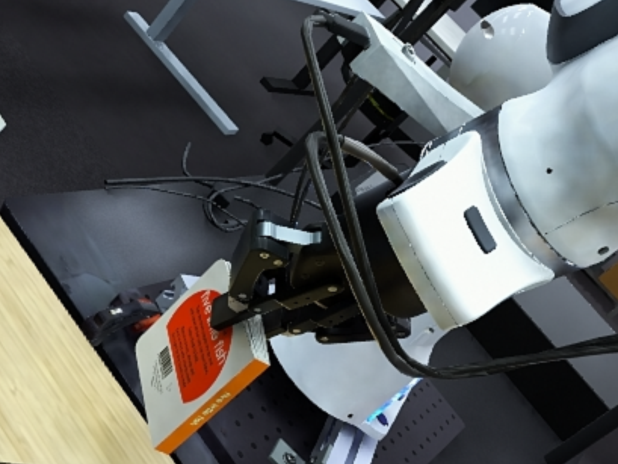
Relative to the camera, the spot at (375, 357) sits at a depth of 32.1 inches.
For the spot at (369, 411) versus the spot at (380, 281), the deeper object is the spot at (369, 411).
In the depth comparison of the spot at (322, 18) and the spot at (73, 230), the closer one is the spot at (322, 18).
The estimated depth of the spot at (609, 228) from the camera is 15.8 inches.
The estimated depth of the spot at (70, 183) from the camera is 92.5 inches.
The vector from the spot at (609, 228) to the spot at (322, 18) has a length of 6.6 inches.
